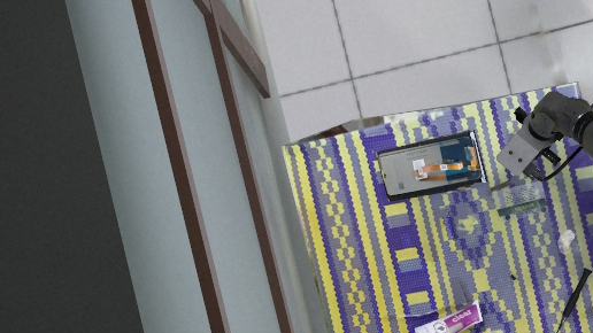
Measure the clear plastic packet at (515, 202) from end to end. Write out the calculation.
Physical size ≈ 8.5 cm
Endpoints: (496, 207), (544, 196)
Apparent size = √((544 - 496)² + (207 - 196)²) = 49 px
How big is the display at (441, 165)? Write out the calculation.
Physical size ≈ 16.5 cm
Endpoints: (382, 178), (475, 158)
Apparent size = √((475 - 382)² + (178 - 158)²) = 95 px
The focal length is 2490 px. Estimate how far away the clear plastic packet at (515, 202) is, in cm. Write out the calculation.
Depth = focal length · physical size / apparent size = 2490 · 8.5 / 49 = 431.9 cm
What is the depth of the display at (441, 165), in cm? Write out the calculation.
Depth = focal length · physical size / apparent size = 2490 · 16.5 / 95 = 432.5 cm
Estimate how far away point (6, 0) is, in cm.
517.0
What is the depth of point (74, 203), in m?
5.126
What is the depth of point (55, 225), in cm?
512.4
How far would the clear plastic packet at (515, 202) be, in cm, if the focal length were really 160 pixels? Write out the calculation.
Depth = focal length · physical size / apparent size = 160 · 8.5 / 49 = 27.8 cm
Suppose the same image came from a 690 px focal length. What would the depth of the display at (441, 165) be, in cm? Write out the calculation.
Depth = focal length · physical size / apparent size = 690 · 16.5 / 95 = 119.8 cm
